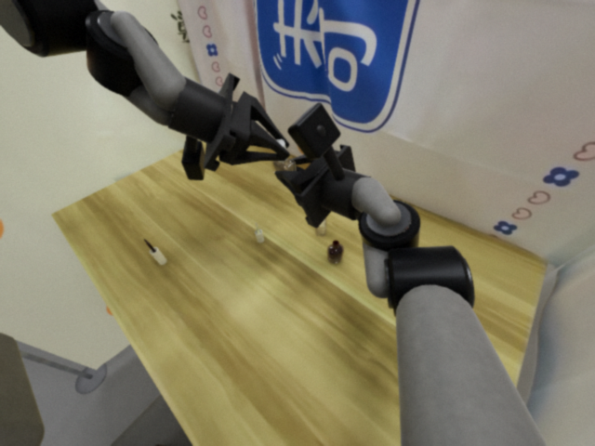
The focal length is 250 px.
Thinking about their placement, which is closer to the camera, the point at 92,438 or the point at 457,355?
the point at 457,355

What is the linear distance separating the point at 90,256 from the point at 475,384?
0.705 meters

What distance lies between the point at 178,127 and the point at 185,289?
331mm

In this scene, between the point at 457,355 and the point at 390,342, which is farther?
the point at 390,342

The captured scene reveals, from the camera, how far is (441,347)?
0.443 ft

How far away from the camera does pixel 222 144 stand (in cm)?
25.6

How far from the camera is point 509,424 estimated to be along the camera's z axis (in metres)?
0.100

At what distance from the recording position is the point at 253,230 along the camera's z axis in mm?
573

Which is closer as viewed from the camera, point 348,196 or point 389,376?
point 348,196

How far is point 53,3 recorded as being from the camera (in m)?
0.200

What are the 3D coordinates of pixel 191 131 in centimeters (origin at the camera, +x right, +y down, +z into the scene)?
(-11.5, -10.0, 26.7)

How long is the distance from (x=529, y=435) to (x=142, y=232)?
68.6 cm

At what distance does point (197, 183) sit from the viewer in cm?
71.9

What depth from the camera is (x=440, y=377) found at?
12.1 cm

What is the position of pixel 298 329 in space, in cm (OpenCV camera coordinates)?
(0.2, 17.8, 41.1)

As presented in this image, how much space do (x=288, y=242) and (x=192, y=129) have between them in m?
0.326

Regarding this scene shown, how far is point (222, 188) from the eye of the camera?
694mm
